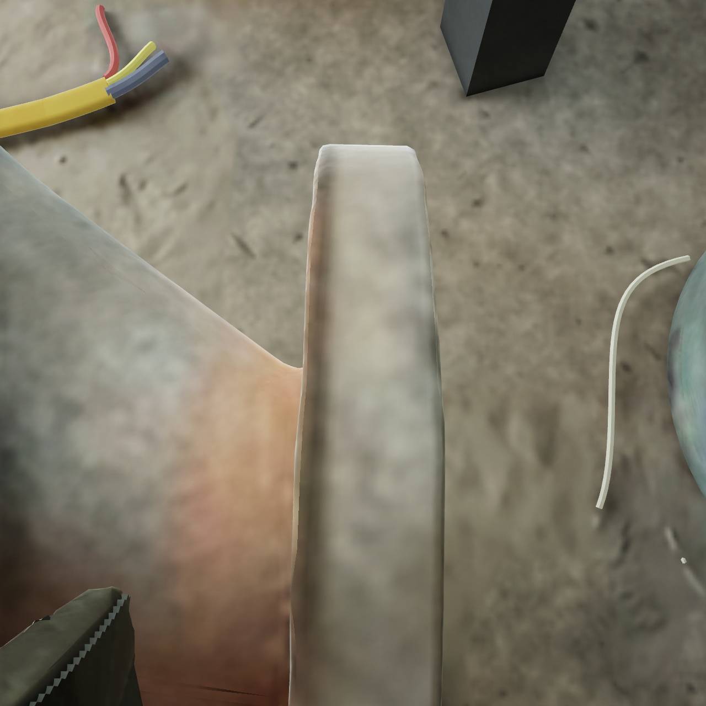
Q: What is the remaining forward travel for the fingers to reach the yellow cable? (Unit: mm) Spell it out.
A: three hundred eighty-six millimetres
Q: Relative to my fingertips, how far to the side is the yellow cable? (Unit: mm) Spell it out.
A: one hundred fifty millimetres left
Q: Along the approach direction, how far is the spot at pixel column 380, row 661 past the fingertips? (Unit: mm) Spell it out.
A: nineteen millimetres
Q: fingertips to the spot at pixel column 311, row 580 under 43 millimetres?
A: yes
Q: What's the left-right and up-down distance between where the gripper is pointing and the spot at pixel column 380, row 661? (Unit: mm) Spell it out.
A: four millimetres left / twenty millimetres down
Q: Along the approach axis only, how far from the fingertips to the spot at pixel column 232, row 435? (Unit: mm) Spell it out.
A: eighty-four millimetres
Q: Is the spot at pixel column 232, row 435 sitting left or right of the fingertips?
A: left
